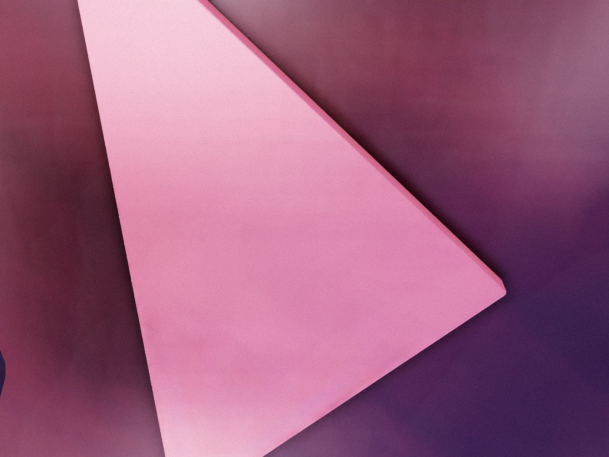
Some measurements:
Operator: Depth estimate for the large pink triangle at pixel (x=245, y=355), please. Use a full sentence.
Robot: Measured from the camera, the large pink triangle at pixel (x=245, y=355) is 0.127 meters away.
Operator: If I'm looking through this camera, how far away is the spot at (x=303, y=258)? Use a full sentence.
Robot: In camera coordinates, the spot at (x=303, y=258) has a depth of 0.114 meters.
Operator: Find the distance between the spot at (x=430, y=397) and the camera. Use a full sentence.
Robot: The spot at (x=430, y=397) is at a depth of 0.139 meters.
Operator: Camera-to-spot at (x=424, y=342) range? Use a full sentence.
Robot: Judging by eye, the spot at (x=424, y=342) is 0.125 meters from the camera.
